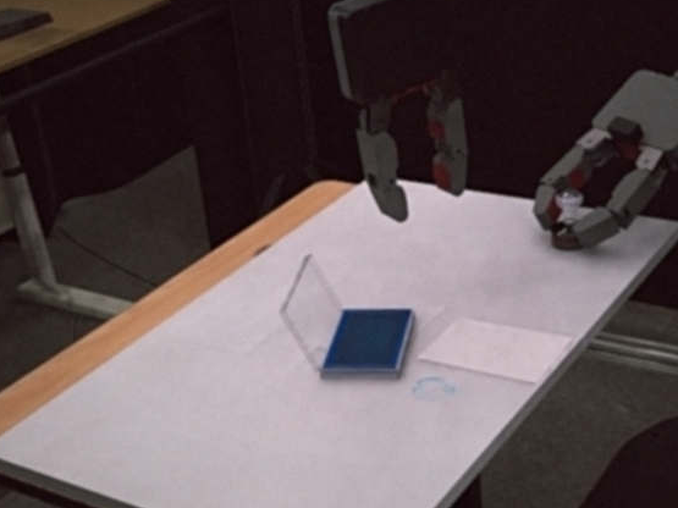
Question: Please tell me the depth of the white paper sheet at x=484, y=347 as seen from the camera. (in metres) Answer in a sentence.
Answer: Its depth is about 1.46 m.

Question: Which would the camera see as farther away: the black round stamp at x=566, y=227 or point x=106, y=404? Answer in a sentence.
Answer: The black round stamp at x=566, y=227 is deeper.

Question: How far does point x=194, y=197 lie from the point of view of this shot (metres)? Answer in a sentence.
Answer: It's about 3.51 m away.

Question: Out of point x=270, y=357 and point x=540, y=424, which one is the farther away? Tell me briefly.
Answer: Point x=540, y=424, I'd say.

Question: Tell me if point x=224, y=288 is nearer to the camera than 3 m. True or false?
Answer: True

Question: Tell me the distance from the viewpoint to point x=163, y=371. (in metres) Tell me briefly.
Answer: Approximately 1.49 m.

Question: Distance of point x=88, y=502 from the lens (metres)? Tell me briefly.
Answer: Looks like 1.31 m.

Question: Any idea how far the black round stamp at x=566, y=227 is from point x=88, y=502 (metres)? Tell me briefly.
Answer: About 0.71 m.

